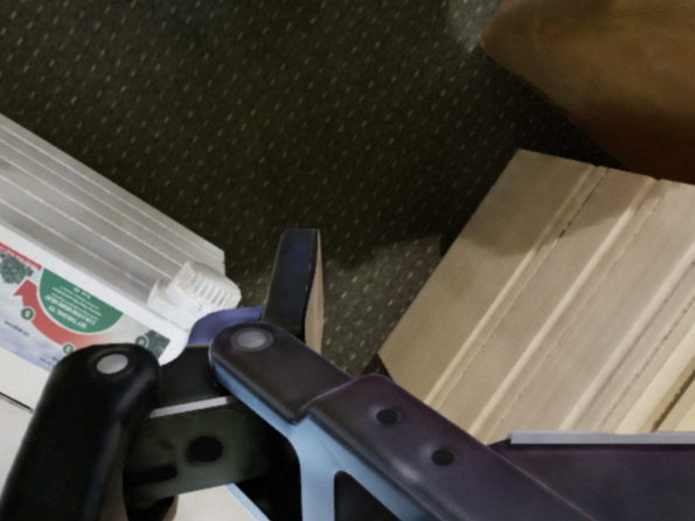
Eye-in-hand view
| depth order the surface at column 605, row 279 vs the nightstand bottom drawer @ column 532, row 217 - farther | The nightstand bottom drawer @ column 532, row 217. |
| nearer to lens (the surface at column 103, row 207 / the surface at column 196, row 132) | The surface at column 103, row 207. |
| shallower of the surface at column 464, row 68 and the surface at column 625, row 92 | The surface at column 625, row 92. |
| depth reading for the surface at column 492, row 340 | 95.0 centimetres. |
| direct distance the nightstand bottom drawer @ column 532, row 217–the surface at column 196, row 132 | 52.5 centimetres. |
